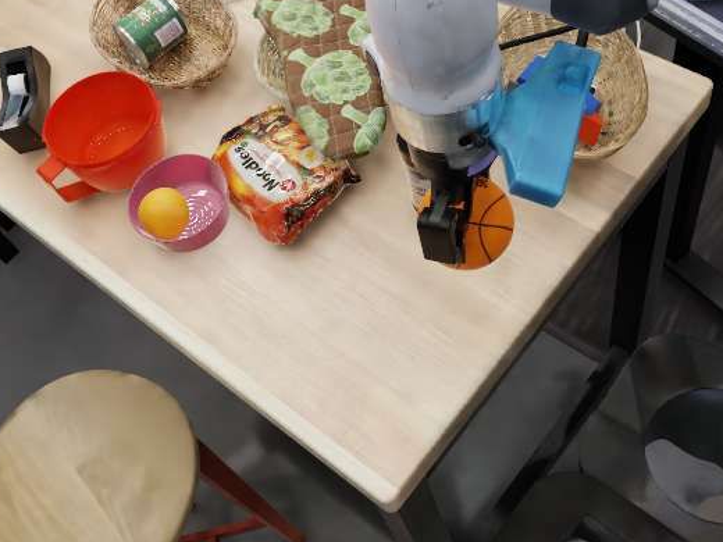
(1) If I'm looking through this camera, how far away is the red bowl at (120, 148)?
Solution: 116.6 centimetres
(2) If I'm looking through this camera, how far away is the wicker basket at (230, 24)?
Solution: 118.0 centimetres
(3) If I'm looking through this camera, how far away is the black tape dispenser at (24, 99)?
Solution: 121.9 centimetres
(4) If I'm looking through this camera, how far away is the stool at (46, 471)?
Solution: 134.3 centimetres
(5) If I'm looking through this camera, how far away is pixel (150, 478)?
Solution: 130.6 centimetres
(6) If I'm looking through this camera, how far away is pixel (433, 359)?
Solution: 96.3 centimetres
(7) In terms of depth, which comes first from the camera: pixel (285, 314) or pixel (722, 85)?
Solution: pixel (285, 314)
